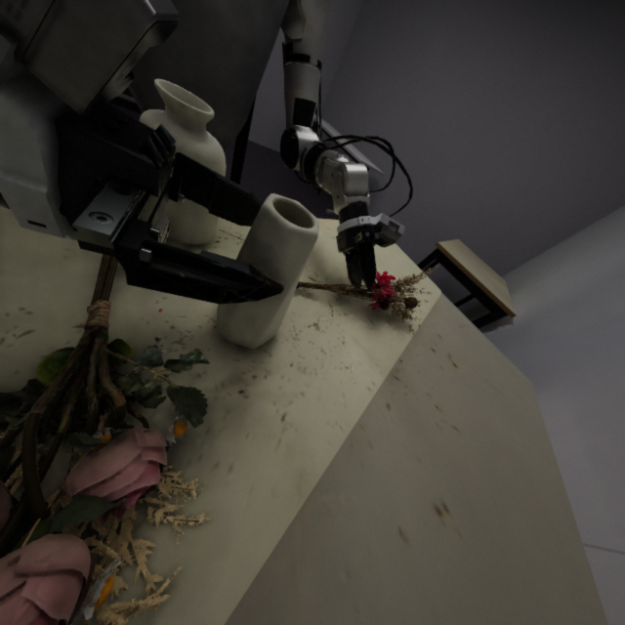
Q1. Checking: how far is the pink flower bouquet located at x=109, y=472 from my camera right now?
A1. 90 millimeters.

Q2. Checking: how far is the spot at pixel x=229, y=498 from my camera right now?
A2. 135 millimeters.

Q3. Checking: how far is the spot at pixel x=245, y=515 from my camera right now?
A3. 134 millimeters.

Q4. Checking: how far is the spot at pixel x=115, y=457 from my camera right now?
A4. 93 millimeters.

